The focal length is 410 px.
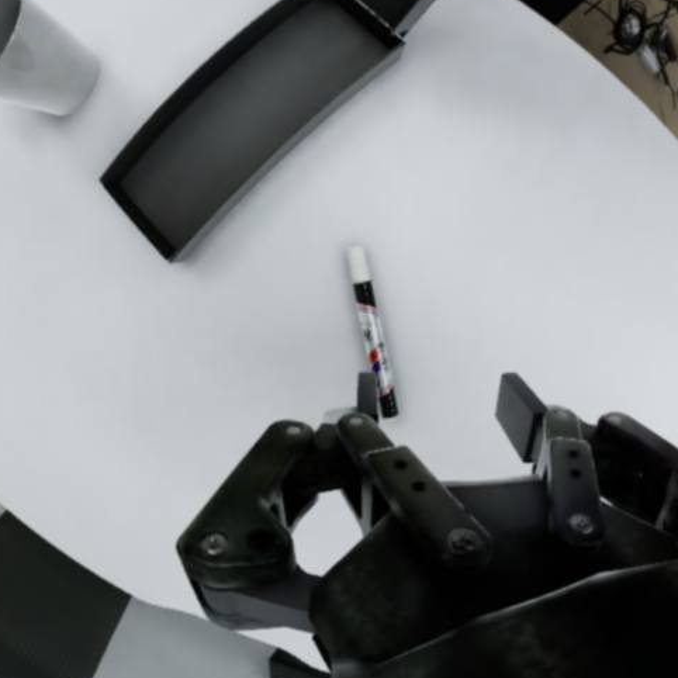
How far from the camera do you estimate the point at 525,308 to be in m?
0.32

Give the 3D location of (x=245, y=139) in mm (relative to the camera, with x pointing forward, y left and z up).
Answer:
(289, 77, 155)

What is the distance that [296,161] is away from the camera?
29.4 centimetres

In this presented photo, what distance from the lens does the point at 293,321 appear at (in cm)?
32.5

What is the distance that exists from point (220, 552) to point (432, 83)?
335 millimetres

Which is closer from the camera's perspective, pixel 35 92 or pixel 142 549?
pixel 35 92

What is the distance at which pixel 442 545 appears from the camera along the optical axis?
6.7 cm

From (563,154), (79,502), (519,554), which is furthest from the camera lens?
(79,502)

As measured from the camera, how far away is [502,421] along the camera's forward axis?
15.5 centimetres

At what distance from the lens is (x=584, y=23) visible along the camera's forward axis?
31.93 inches

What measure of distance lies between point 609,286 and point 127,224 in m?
0.43

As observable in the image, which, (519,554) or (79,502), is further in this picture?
(79,502)

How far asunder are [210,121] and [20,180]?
21.7cm

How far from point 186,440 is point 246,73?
0.32m

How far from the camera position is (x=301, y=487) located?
116 millimetres

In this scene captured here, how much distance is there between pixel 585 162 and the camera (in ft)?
0.94

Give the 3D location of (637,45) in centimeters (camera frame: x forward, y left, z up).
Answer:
(64.9, -76.4, 77.2)

